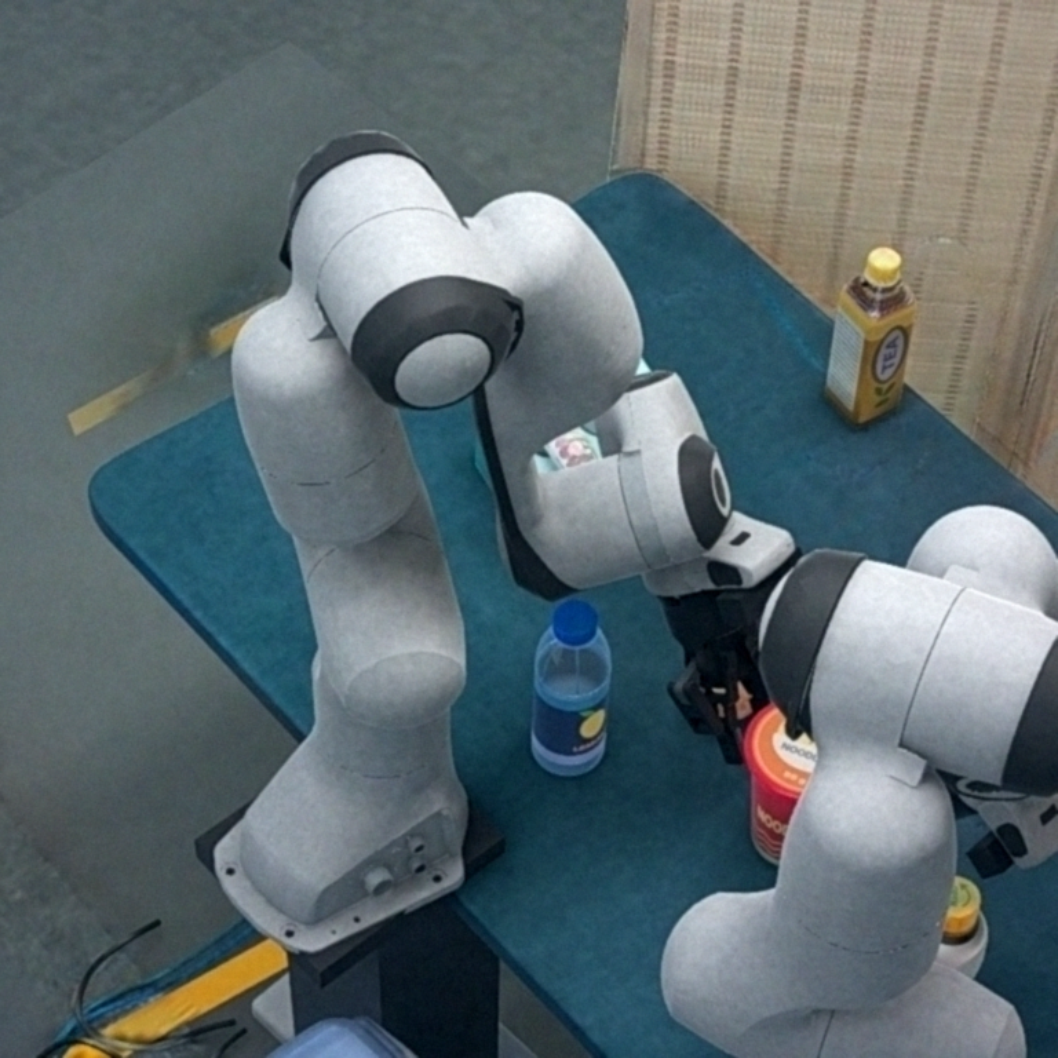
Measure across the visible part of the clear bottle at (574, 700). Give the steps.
True size ≈ 6.4 cm
Edge pixels: (533, 698), (607, 702)
Size in the image = √((607 - 533)² + (702 - 698)²) = 74 px
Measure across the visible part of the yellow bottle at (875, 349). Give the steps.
True size ≈ 7.2 cm
Edge pixels: (832, 343), (907, 355)
Size in the image = √((907 - 832)² + (355 - 343)²) = 76 px
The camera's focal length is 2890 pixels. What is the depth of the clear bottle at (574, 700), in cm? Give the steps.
Distance from the camera = focal length · true size / size in the image = 2890 · 6.4 / 74 = 249.9 cm
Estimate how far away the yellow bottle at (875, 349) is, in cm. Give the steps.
Distance from the camera = focal length · true size / size in the image = 2890 · 7.2 / 76 = 273.8 cm
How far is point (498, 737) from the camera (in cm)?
255.7
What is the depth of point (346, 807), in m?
2.36
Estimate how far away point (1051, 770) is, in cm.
171.6
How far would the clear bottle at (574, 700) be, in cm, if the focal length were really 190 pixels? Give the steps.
Distance from the camera = focal length · true size / size in the image = 190 · 6.4 / 74 = 16.4 cm
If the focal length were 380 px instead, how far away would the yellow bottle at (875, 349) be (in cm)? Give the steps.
Distance from the camera = focal length · true size / size in the image = 380 · 7.2 / 76 = 36.0 cm
